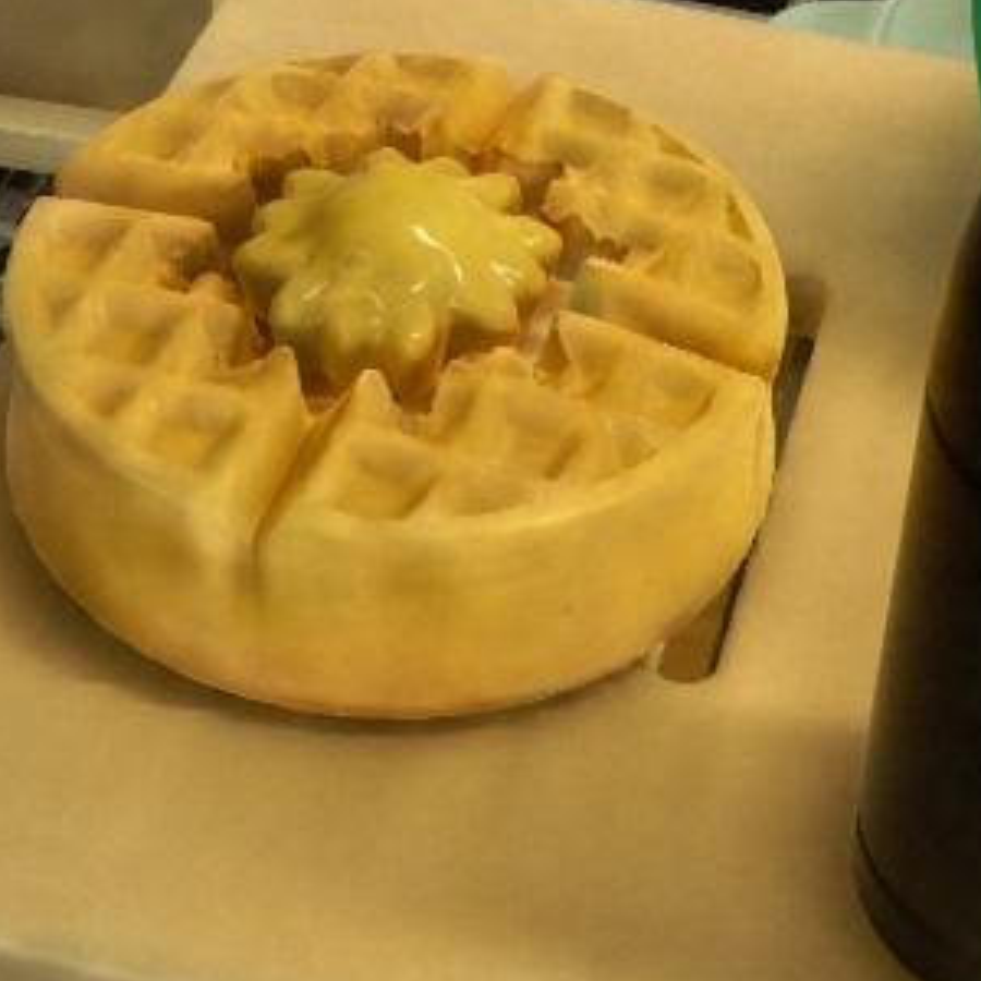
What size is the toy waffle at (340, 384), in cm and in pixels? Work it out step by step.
True size ~ 6.6 cm
Edges: (13, 384), (771, 384)
Size in the image = 771 - 13 = 758 px
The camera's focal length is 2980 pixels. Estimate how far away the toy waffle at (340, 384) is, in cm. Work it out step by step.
Depth = focal length * true size / size in the image = 2980 * 6.6 / 758 = 25.9 cm
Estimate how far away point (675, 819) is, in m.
0.250
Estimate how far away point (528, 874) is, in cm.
24.5
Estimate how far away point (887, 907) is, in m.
0.236
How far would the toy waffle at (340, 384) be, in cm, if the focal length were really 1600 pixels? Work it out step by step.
Depth = focal length * true size / size in the image = 1600 * 6.6 / 758 = 13.9 cm
